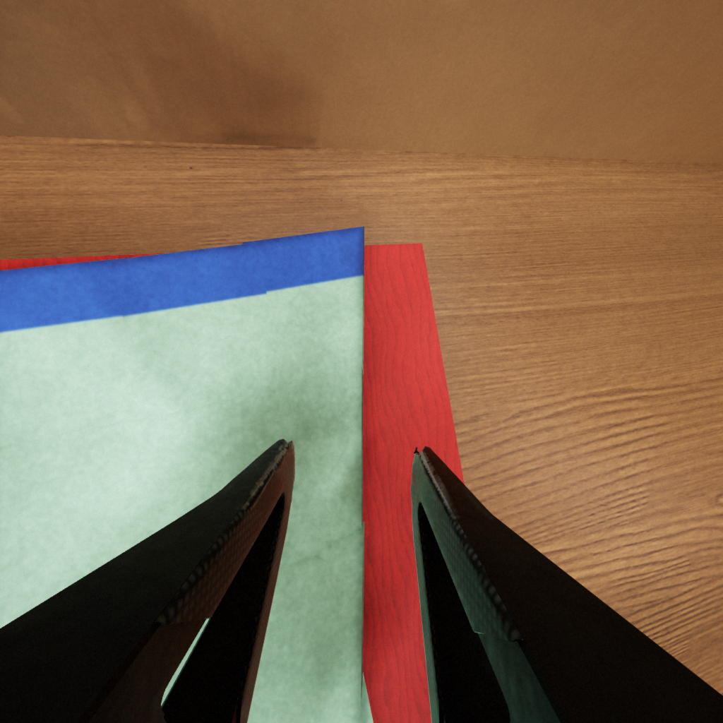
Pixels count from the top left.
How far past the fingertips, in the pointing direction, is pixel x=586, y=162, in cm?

33.9 cm.

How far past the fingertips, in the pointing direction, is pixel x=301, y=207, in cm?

22.8 cm.

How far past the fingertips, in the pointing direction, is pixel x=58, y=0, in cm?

15.4 cm.

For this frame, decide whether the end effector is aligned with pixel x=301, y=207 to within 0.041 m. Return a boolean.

False

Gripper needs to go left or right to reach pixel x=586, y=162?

Right.

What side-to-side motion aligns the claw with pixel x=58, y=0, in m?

Left: 0.152 m.

